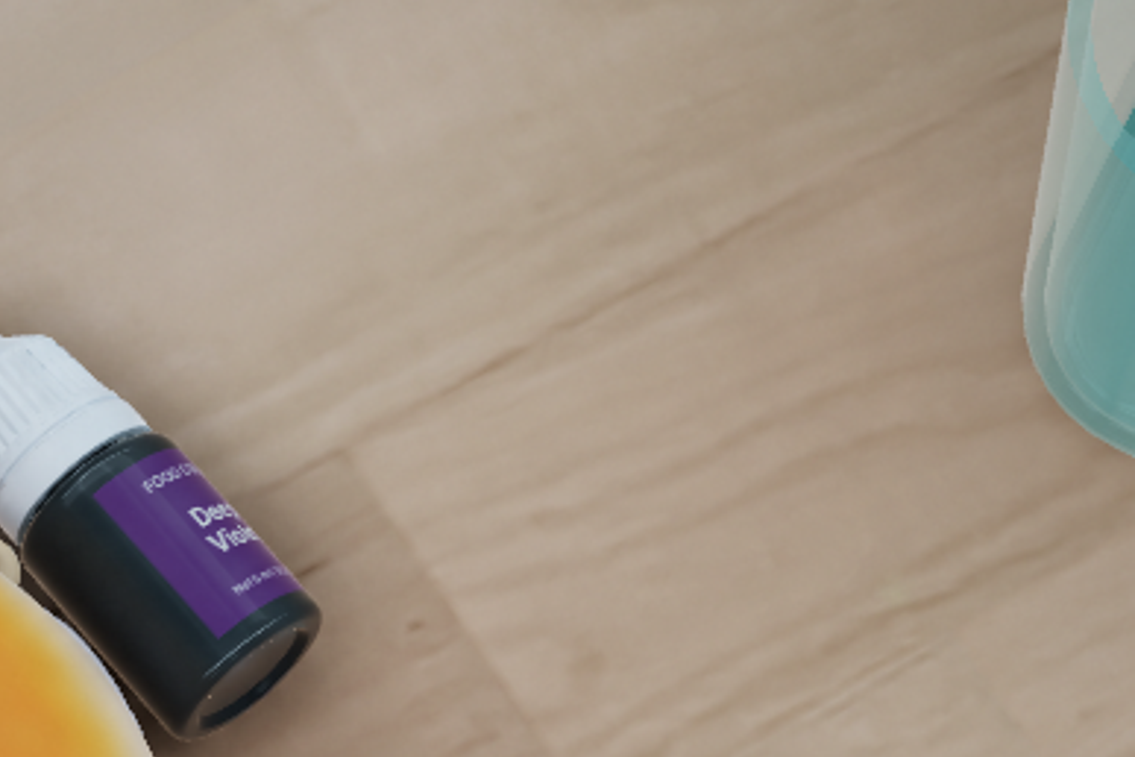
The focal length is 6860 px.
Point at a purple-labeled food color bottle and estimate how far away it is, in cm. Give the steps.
Location: (156, 570)
Opposite edges: (95, 648), (240, 519)
Size in pixels = sqrt((240 - 95)**2 + (648 - 519)**2) = 194 px
Actual size ~ 1.8 cm
Distance from the camera = focal length * actual size / size in pixels = 6860 * 1.8 / 194 = 63.6 cm
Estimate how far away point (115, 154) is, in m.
0.684
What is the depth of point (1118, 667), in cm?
67.0
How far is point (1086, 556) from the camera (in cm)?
67.3
